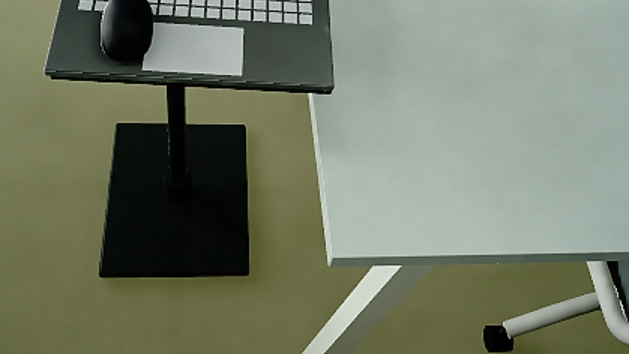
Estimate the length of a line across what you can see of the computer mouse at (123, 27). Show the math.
True span ≈ 5.6 cm
Opposite edges: (100, 27), (152, 27)
Span in the image = 152 - 100 = 52 px
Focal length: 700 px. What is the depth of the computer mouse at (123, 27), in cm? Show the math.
Depth = focal length * true span / span in the image = 700 * 5.6 / 52 = 75.4 cm
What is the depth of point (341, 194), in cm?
83.2
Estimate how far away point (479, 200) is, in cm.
84.9
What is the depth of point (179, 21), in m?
0.823
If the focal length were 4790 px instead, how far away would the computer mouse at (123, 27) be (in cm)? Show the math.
Depth = focal length * true span / span in the image = 4790 * 5.6 / 52 = 515.8 cm
